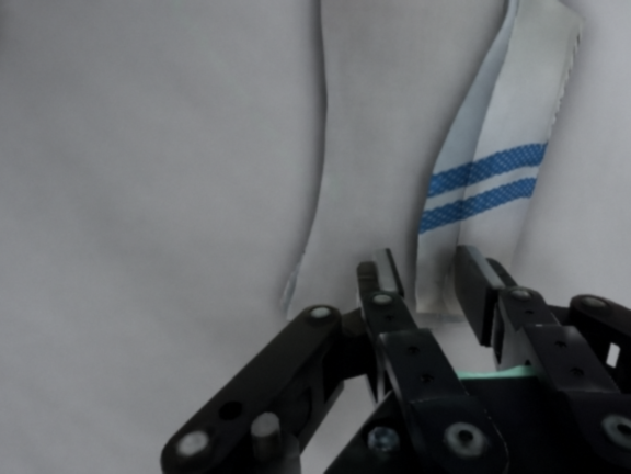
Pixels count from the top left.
The remaining forward travel before the fingers are even with point [614, 132] is 2.7 cm.
The remaining forward travel before the fingers are even with point [532, 184] is 1.4 cm.
The remaining forward travel before the fingers are even with point [618, 140] is 2.7 cm.
Depth aside, aligning with point [532, 184] needs a move of 4.8 cm right and 3.1 cm up.
The arm's lateral step to align the jaws with point [618, 140] is 8.8 cm right.
Compared with the fingertips, point [614, 132] sits off to the side by 8.5 cm right.
